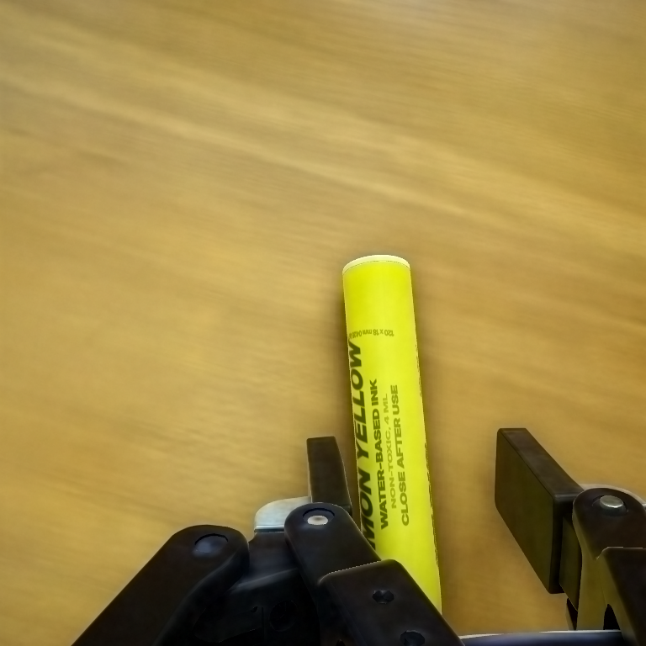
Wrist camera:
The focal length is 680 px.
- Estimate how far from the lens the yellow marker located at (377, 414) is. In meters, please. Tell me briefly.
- Approximately 0.164 meters.
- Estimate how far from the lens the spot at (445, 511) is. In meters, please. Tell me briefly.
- Approximately 0.175 meters.
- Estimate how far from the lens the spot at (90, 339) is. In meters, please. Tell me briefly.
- Approximately 0.184 meters.
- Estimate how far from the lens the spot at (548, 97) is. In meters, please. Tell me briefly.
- Approximately 0.221 meters.
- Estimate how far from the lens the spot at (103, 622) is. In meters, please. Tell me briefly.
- Approximately 0.093 meters.
